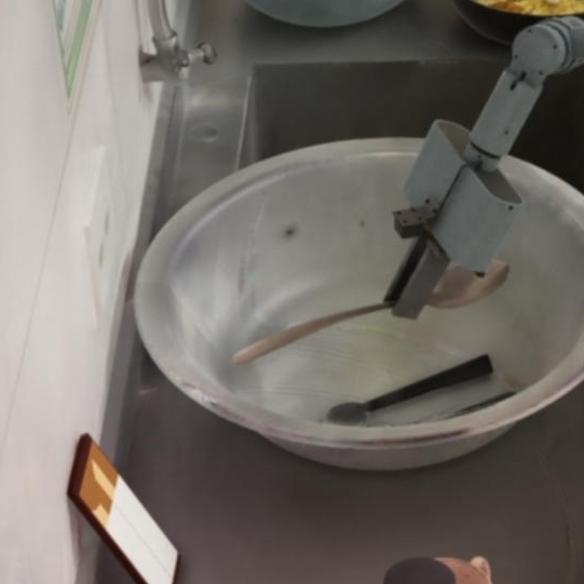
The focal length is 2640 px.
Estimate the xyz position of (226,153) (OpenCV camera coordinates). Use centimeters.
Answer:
(-7.7, -16.1, 308.2)

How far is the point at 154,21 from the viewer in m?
2.87

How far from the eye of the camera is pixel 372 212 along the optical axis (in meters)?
2.86

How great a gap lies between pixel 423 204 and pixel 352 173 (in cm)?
17.6

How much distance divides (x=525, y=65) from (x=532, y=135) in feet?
2.17

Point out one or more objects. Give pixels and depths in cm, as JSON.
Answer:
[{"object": "thin rectangular slab", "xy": [97, 487], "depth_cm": 244.3}, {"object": "black utensil", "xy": [360, 413], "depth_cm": 268.9}, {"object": "metal tap", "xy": [165, 68], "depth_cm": 290.9}]

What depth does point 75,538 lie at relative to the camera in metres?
2.45

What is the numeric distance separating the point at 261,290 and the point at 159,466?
0.27 metres

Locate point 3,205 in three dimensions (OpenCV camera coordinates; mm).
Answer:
(-233, -70, 2127)

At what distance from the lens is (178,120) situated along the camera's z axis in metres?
3.11

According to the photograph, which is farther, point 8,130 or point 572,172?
point 572,172

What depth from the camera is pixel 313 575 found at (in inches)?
99.32

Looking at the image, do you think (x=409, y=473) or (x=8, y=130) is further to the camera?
(x=409, y=473)

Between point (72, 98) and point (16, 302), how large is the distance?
341 millimetres

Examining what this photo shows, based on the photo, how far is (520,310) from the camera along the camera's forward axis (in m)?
2.80

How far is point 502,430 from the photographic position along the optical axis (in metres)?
2.62

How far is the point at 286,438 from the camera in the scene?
2.50 metres

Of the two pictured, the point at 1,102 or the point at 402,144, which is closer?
the point at 1,102
